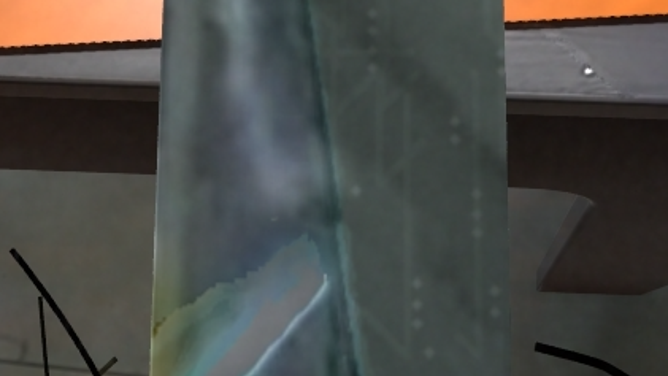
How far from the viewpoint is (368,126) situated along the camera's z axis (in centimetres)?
11.7

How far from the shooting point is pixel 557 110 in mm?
225

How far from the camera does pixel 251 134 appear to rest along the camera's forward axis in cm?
11.7

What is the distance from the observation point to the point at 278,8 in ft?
0.394

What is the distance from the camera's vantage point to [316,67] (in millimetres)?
118

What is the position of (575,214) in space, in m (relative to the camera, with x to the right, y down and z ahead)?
(0.103, 0.012, 0.379)

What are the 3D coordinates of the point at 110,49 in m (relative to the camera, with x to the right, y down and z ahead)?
(-0.055, -0.034, 0.220)

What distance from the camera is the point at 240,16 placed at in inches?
4.71

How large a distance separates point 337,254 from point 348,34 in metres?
0.030

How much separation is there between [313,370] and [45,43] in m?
0.139

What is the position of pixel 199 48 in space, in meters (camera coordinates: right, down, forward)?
(-0.018, -0.018, 0.119)

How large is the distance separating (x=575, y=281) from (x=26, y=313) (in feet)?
1.153

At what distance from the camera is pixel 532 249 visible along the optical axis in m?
0.588

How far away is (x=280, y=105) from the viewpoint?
0.385 feet

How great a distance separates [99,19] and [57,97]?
0.082ft

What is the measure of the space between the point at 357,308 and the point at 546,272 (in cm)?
41.5

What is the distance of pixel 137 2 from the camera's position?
0.220m

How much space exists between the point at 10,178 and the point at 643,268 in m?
0.406
